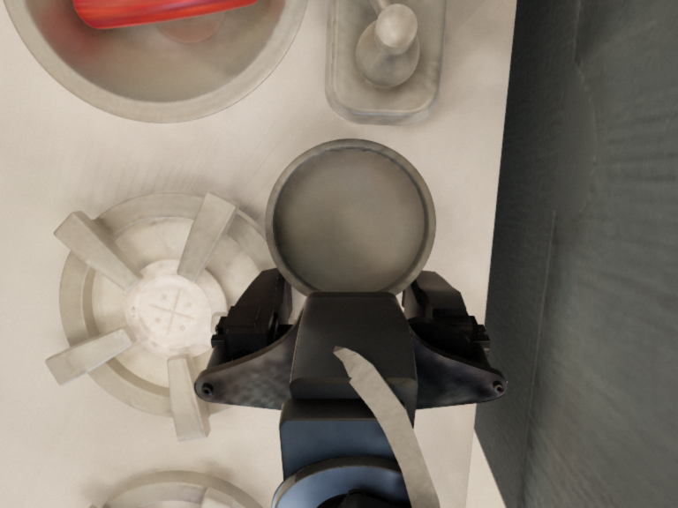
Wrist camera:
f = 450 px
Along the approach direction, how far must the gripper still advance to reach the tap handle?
0.021 metres
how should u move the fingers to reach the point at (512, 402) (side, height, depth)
right 0.137 metres, down 0.170 metres and forward 0.095 metres
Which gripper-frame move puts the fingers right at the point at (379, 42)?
right 0.013 metres, up 0.099 metres and forward 0.027 metres
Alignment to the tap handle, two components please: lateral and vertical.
right 0.019 metres and up 0.103 metres
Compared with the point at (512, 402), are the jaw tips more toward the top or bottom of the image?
top
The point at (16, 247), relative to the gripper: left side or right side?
left
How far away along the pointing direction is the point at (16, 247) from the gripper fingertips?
0.053 metres
